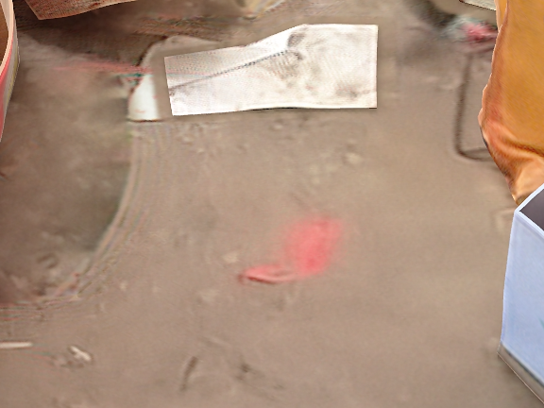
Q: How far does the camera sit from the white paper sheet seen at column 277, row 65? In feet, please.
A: approx. 7.4 feet
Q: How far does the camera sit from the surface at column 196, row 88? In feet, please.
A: approx. 7.3 feet
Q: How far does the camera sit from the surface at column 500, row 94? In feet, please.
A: approx. 6.7 feet
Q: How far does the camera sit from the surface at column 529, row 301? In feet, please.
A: approx. 5.9 feet
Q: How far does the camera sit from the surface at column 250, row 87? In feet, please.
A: approx. 7.3 feet
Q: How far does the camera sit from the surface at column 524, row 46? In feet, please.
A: approx. 6.4 feet
